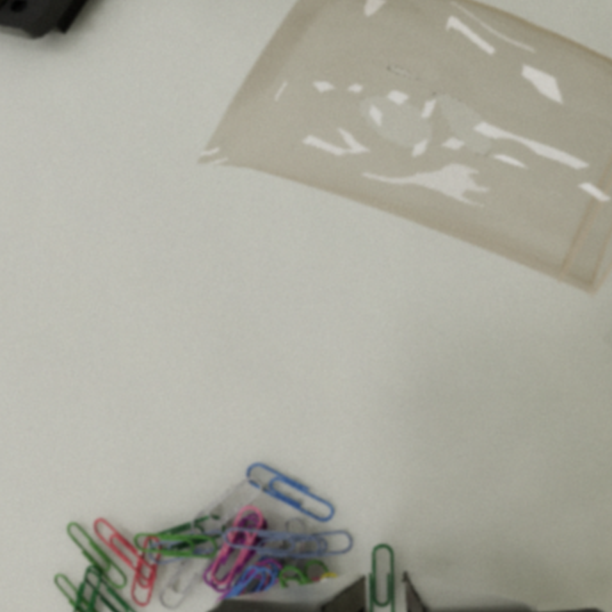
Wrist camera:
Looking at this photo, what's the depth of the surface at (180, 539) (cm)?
16.6 cm

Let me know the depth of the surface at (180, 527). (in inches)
6.8 in

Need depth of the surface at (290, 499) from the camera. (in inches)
6.5 in

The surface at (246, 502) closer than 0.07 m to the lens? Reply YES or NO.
NO

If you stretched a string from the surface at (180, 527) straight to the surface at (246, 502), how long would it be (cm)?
2.8 cm

